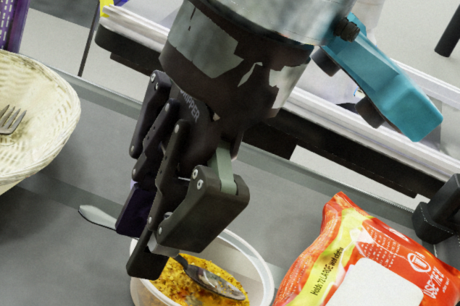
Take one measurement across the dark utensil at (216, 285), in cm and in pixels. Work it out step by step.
Physical size ≈ 5.6 cm
Edges: (183, 267), (243, 300)
Size in the image = sqrt((243 - 183)^2 + (300 - 267)^2) = 68 px
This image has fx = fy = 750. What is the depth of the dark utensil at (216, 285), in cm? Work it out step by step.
Depth = focal length * physical size / size in the image = 750 * 5.6 / 68 = 61.8 cm
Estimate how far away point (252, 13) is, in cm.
36.1
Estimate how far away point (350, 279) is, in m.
0.616
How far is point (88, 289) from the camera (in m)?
0.578
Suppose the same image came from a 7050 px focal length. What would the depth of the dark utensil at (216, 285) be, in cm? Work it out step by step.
Depth = focal length * physical size / size in the image = 7050 * 5.6 / 68 = 580.6 cm
